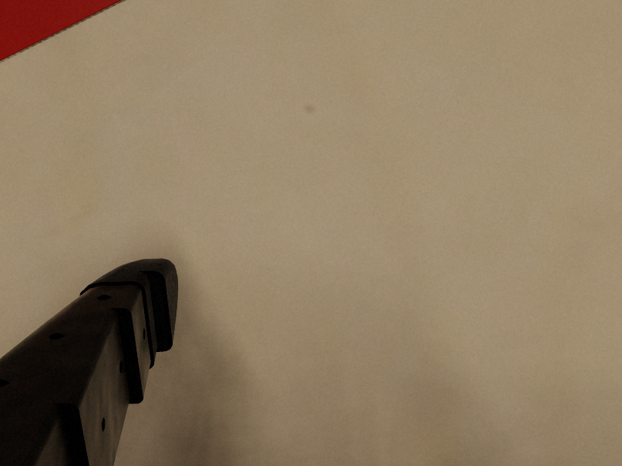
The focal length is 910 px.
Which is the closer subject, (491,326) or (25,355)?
(25,355)

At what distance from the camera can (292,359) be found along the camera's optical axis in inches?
6.21

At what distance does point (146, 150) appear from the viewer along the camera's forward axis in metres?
0.165

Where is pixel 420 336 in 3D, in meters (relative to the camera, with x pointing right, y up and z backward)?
(0.019, -0.018, -0.155)

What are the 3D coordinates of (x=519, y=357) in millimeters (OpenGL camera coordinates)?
(35, -21, -153)

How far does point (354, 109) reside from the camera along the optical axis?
16.1 cm

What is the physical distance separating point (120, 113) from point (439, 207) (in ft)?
0.198

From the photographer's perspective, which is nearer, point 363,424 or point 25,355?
point 25,355

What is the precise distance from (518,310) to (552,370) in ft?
0.037

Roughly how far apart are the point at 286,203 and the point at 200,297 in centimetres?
2.2

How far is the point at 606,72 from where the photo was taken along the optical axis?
156 millimetres

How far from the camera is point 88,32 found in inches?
6.65

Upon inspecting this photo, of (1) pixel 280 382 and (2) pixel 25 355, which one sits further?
(1) pixel 280 382

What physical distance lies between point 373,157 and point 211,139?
0.096 ft

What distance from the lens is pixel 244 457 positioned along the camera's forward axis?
157 millimetres

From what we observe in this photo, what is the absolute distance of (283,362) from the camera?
15.8cm

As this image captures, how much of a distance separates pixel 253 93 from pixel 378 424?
0.204 feet

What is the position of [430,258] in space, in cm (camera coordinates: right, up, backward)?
(2.1, -0.4, -15.6)

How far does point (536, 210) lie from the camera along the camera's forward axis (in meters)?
0.155

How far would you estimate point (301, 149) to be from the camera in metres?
0.161

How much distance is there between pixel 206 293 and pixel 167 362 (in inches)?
0.54
